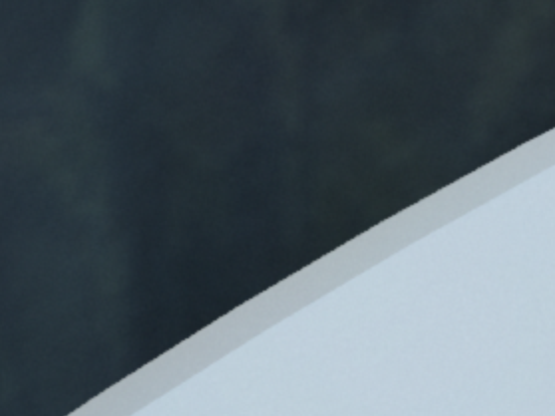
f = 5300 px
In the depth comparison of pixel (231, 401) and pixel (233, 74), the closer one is pixel (231, 401).
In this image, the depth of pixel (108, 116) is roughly 91.2 centimetres.
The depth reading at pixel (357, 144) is 94.1 centimetres.
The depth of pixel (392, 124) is 94.0 centimetres.
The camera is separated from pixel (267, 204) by 94.6 centimetres.
